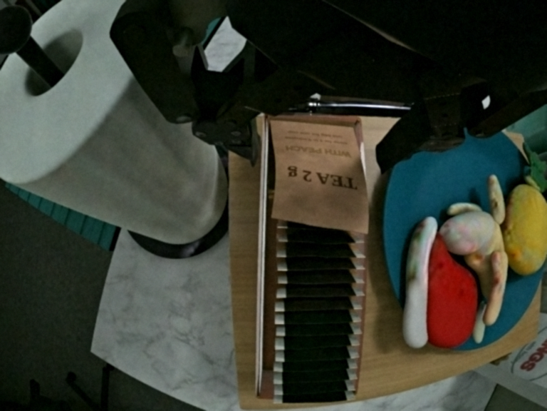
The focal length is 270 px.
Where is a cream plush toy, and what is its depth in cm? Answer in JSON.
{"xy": [481, 250], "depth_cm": 20.5}
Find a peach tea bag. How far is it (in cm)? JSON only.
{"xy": [317, 192], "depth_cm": 17.8}
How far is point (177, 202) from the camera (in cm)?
20.8
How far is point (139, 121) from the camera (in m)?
0.11
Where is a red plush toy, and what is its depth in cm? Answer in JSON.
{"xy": [447, 321], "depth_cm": 18.8}
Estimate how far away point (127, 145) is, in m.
0.12
